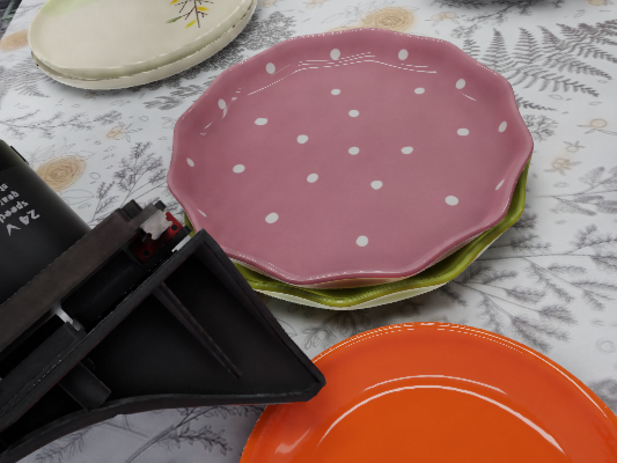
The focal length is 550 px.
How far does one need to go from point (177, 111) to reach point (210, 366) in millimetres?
263

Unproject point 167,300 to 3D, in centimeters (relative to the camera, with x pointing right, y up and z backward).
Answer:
(-4.8, -2.4, -18.6)

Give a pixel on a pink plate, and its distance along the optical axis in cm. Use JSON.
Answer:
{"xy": [389, 166], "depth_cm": 30.2}

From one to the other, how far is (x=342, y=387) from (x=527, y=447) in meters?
0.077

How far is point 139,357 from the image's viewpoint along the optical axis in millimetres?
191

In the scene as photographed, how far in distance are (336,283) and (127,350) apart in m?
0.100

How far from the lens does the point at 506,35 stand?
404 millimetres

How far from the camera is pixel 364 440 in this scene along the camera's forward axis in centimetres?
22.8

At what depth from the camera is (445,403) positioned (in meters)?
0.232

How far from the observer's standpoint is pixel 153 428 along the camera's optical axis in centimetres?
25.2

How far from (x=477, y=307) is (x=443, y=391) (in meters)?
0.050

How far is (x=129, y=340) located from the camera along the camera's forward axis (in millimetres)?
190

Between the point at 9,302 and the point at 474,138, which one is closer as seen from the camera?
the point at 9,302

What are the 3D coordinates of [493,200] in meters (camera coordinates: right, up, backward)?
(0.091, 0.015, -0.269)

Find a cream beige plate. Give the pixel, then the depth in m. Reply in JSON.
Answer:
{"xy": [158, 74], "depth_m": 0.432}

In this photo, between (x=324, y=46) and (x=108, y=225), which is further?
(x=324, y=46)

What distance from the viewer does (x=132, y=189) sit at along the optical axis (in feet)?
1.195

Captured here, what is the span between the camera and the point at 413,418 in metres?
0.230
